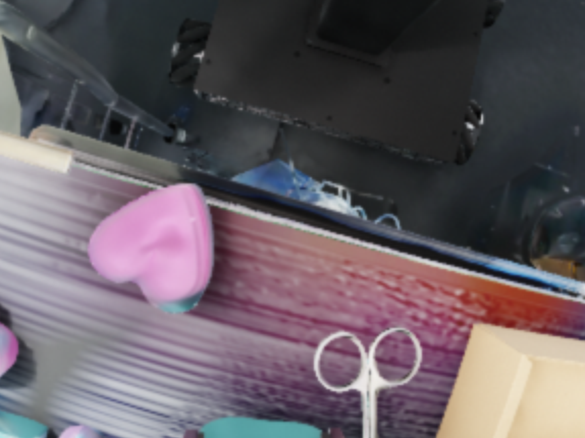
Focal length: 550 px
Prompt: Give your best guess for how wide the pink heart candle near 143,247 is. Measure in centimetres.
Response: Roughly 3.9 cm

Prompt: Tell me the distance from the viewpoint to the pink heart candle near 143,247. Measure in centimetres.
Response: Roughly 18.9 cm

